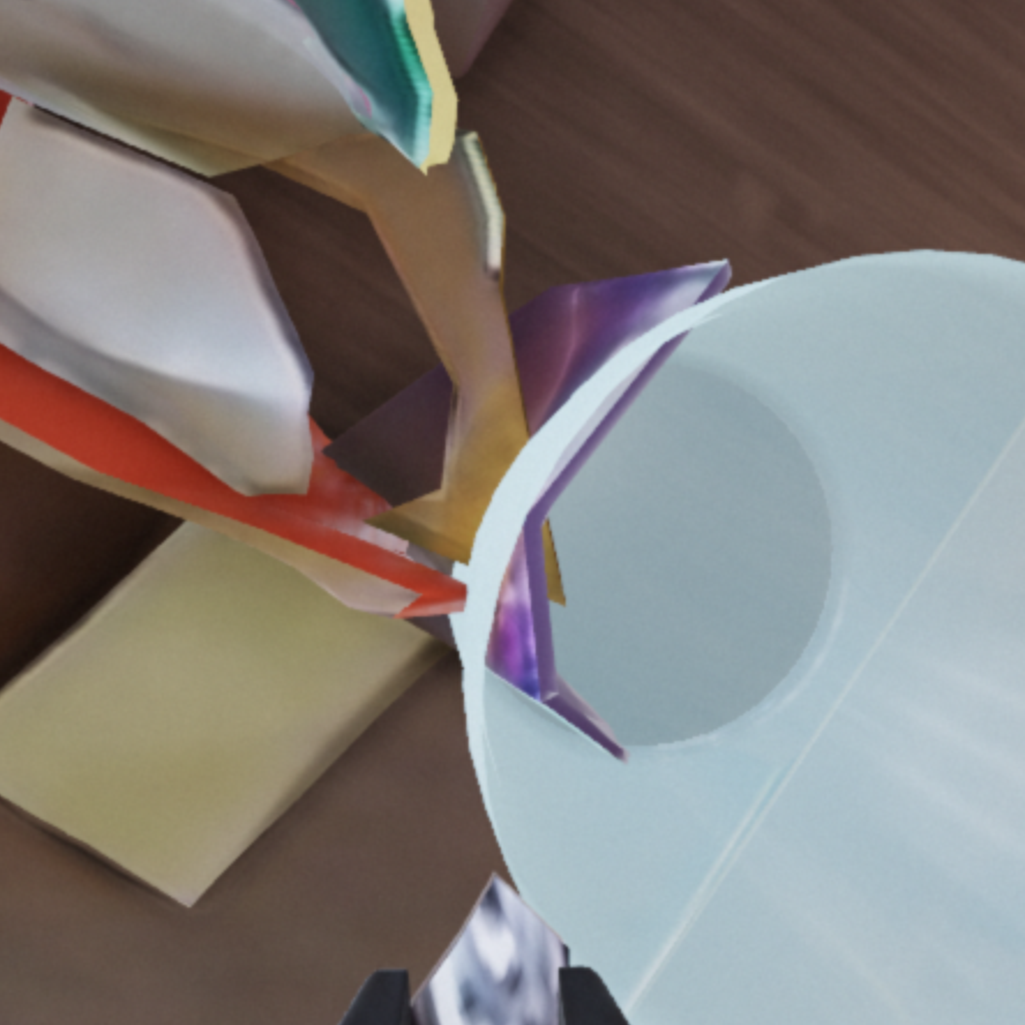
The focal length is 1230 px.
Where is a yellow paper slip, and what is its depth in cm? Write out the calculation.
Position in the image: (241, 670)
Endpoints: (97, 602), (292, 801)
Apparent size = sqrt((292 - 97)^2 + (801 - 602)^2) = 279 px
Real size ≈ 6.5 cm
Distance from the camera = focal length * real size / apparent size = 1230 * 6.5 / 279 = 28.7 cm
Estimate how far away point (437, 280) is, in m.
0.21
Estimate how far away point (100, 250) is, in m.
0.21
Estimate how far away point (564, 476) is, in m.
0.20
